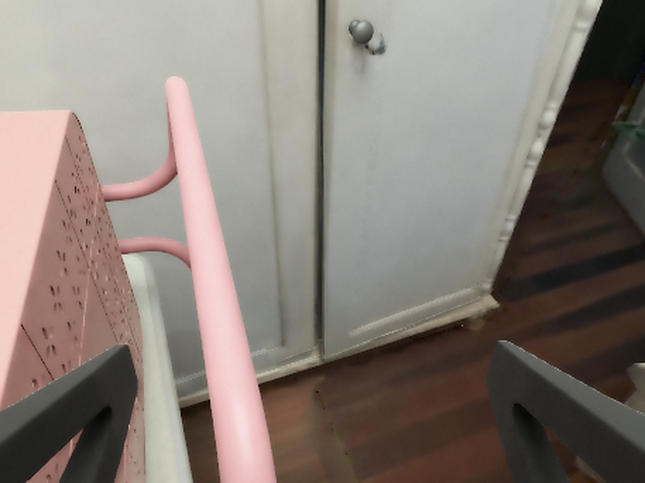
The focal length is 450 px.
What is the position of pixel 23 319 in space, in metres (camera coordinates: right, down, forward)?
(-0.137, 0.036, 0.203)

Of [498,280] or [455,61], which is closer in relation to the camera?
[455,61]

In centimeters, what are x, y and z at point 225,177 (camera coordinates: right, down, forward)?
(-16.8, -10.9, 78.0)

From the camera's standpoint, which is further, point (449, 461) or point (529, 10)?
point (449, 461)

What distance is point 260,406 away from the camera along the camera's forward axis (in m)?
0.148

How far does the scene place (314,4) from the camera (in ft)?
2.210

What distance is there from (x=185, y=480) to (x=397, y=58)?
0.667m

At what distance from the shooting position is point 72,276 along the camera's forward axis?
293 millimetres

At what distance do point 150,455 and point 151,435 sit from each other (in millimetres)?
20

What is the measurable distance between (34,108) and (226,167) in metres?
0.283

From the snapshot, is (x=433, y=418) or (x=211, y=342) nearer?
(x=211, y=342)

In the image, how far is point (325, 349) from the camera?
1.153m

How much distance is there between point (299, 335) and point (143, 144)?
629 millimetres

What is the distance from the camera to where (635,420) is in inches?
2.85

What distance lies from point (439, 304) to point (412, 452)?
1.292ft

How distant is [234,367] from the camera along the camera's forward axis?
15.4cm

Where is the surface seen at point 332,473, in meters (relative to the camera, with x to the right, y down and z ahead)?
(0.023, 0.564, 1.084)

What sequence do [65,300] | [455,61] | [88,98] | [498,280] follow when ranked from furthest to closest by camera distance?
1. [498,280]
2. [455,61]
3. [88,98]
4. [65,300]

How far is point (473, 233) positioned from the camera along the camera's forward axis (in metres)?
1.146

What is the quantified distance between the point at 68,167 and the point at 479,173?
87.1cm

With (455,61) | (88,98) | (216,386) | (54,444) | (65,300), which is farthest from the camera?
(455,61)

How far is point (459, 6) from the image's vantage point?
0.747 meters

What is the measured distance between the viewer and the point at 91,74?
599mm
